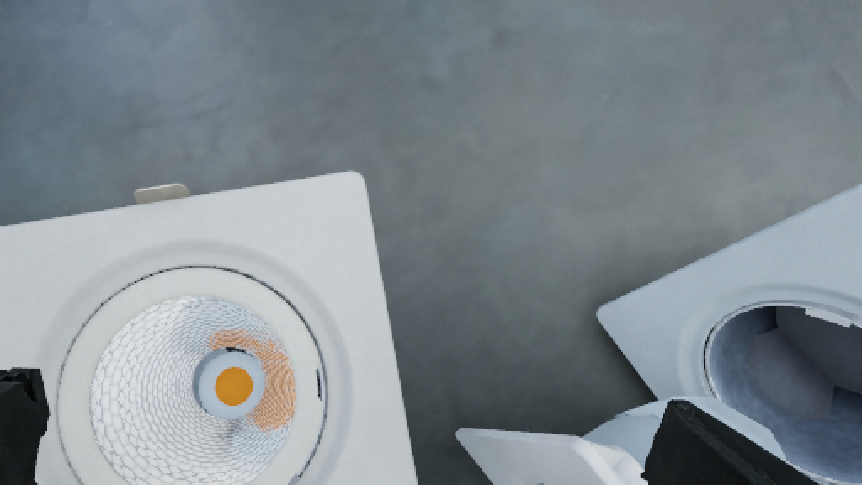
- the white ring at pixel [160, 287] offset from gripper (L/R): left by 3 inches
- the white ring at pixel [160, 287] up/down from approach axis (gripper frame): down by 2 inches
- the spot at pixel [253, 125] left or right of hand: left
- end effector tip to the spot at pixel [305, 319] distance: 5 inches
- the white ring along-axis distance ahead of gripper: 4 inches
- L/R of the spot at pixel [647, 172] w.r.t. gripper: right
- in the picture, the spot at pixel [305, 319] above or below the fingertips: above
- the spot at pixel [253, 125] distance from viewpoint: 12 inches
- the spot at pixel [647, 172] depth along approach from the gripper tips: 9 inches
